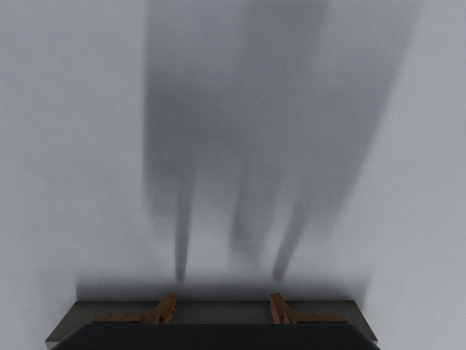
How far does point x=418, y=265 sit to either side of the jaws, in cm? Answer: 16 centimeters to the right
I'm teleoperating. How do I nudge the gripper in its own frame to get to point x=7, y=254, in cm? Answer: 18 centimeters to the left, 3 centimeters up, 1 centimeter forward
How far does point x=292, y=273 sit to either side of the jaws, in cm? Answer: 6 centimeters to the right
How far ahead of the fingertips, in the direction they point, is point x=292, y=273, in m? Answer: 0.01 meters
